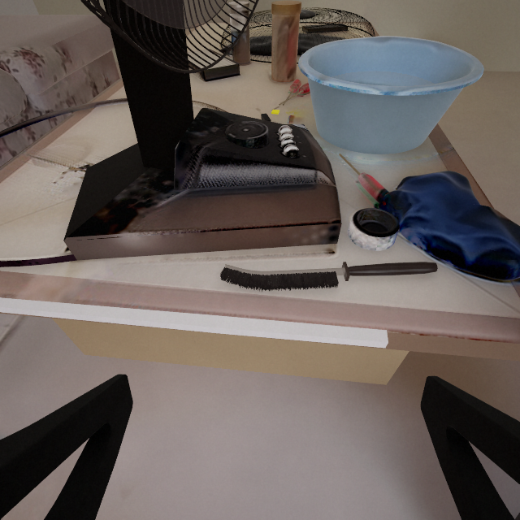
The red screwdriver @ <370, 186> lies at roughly 16.5 in from the camera.
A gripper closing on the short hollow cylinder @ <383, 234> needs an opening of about 2.1 in.
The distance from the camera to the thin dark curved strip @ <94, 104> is 26.3 in.
